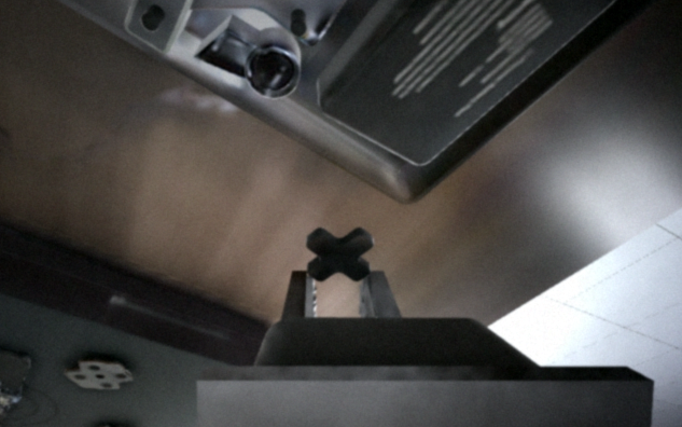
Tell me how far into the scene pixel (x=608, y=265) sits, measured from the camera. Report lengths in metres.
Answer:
Pixel (x=608, y=265) sits about 1.471 m away.
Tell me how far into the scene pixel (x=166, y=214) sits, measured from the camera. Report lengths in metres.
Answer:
Pixel (x=166, y=214) sits about 0.143 m away.
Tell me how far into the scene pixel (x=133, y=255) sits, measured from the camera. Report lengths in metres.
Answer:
Pixel (x=133, y=255) sits about 0.157 m away.
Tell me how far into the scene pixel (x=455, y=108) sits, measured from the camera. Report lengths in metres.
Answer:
Pixel (x=455, y=108) sits about 0.104 m away.
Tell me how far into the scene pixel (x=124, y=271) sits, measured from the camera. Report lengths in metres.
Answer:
Pixel (x=124, y=271) sits about 0.164 m away.
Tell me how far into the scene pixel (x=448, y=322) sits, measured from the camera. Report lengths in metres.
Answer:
Pixel (x=448, y=322) sits about 0.038 m away.
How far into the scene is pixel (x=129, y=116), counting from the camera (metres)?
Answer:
It's about 0.115 m away.
